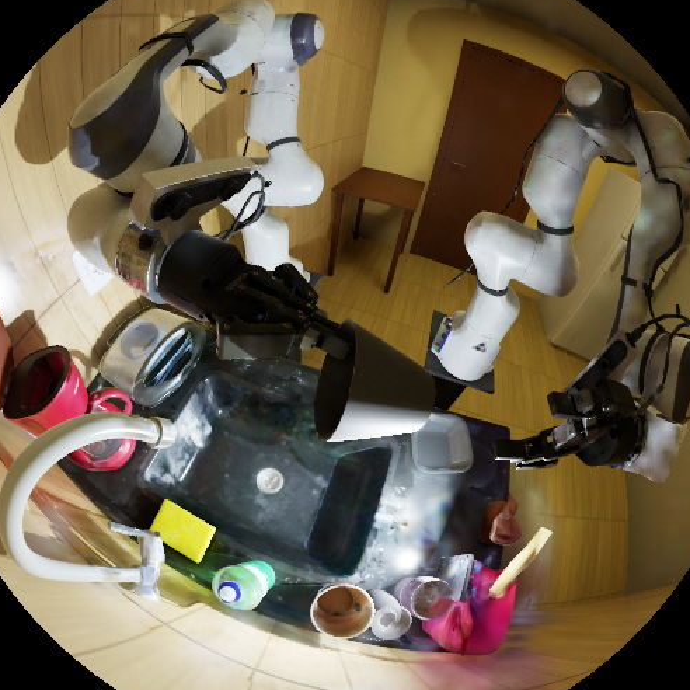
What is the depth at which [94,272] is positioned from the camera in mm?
432

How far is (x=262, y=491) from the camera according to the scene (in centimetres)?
55.6

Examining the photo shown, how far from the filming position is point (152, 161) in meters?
0.178

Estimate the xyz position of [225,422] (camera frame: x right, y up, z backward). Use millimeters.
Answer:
(-295, -193, -645)

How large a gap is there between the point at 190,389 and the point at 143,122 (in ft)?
1.813

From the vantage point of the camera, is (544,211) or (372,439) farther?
(372,439)

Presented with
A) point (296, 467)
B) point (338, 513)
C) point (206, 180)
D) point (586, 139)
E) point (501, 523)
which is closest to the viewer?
point (206, 180)

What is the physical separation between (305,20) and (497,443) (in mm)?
689

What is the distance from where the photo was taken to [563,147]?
29.0 cm

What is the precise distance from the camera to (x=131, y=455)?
1.456 feet

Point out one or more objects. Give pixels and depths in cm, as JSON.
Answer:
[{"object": "tapered cylinder", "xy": [389, 380], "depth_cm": 18.6}, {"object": "rectangular container", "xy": [449, 438], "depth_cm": 57.2}, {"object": "metal tap", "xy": [107, 425], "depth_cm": 10.9}, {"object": "sandwich toaster", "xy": [173, 347], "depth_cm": 54.8}, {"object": "paper cup", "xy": [334, 613], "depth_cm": 32.5}, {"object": "pale yellow utensil", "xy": [528, 557], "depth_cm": 29.8}]

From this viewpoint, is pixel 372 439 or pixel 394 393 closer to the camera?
pixel 394 393

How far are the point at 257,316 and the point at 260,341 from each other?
28 mm

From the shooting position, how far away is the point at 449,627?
245 millimetres

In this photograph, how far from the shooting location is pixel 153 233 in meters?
0.192

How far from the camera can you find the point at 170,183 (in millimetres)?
141

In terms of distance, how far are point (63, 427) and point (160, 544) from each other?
0.760 ft

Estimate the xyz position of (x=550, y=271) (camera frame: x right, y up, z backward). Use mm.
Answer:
(375, 133, -416)
